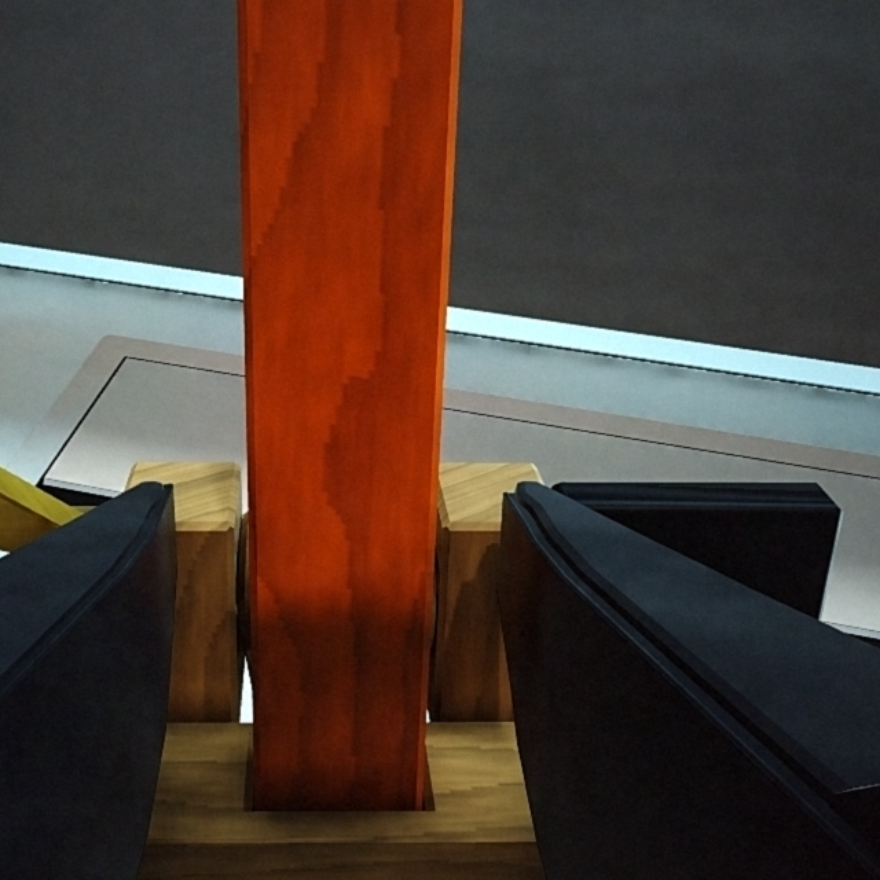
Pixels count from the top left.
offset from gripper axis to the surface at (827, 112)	15.8 cm to the right, 0.4 cm up.
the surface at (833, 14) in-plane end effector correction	15.3 cm to the right, 3.4 cm up.
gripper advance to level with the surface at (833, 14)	28.9 cm.
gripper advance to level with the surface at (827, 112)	29.6 cm.
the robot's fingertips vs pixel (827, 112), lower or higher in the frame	Lower.
